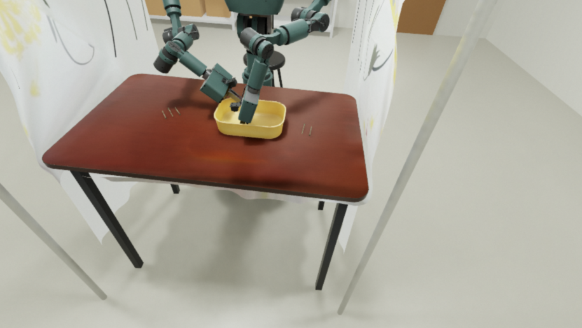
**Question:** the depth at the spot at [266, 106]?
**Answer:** about 107.8 cm

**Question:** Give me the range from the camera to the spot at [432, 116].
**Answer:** about 55.7 cm

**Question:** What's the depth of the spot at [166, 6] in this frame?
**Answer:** about 115.8 cm

